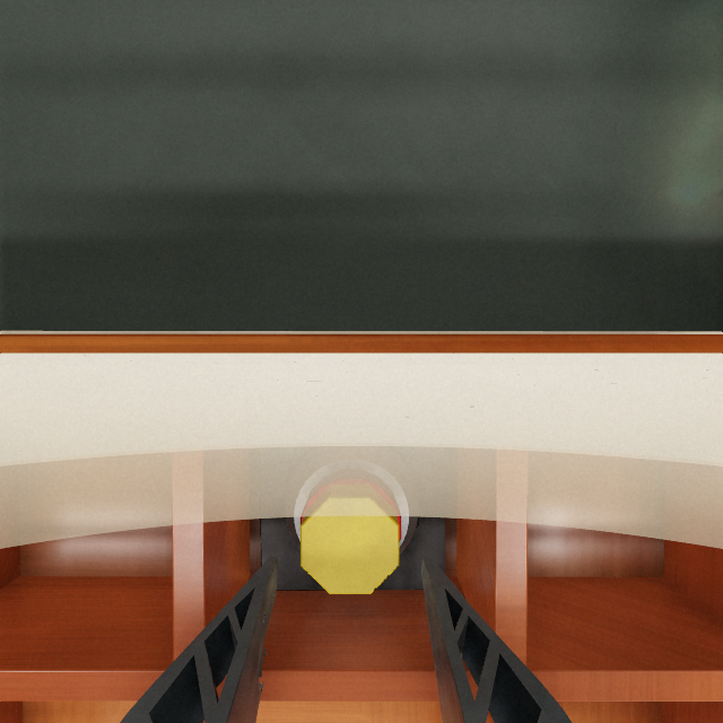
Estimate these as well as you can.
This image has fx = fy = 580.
closer to fingertips, point (425, 40) vs point (566, 617) - point (566, 617)
finger-to-point (133, 67) gap - 30 cm
